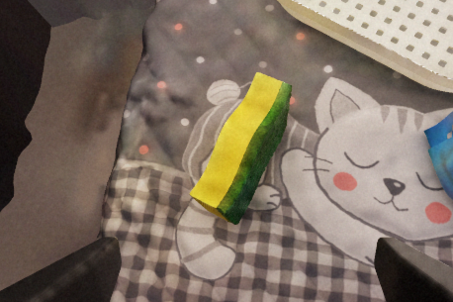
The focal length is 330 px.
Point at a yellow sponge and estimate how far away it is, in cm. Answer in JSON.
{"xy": [235, 145], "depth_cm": 22.0}
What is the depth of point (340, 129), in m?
0.297
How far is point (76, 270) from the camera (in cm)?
7.5
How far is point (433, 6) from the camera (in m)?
0.318
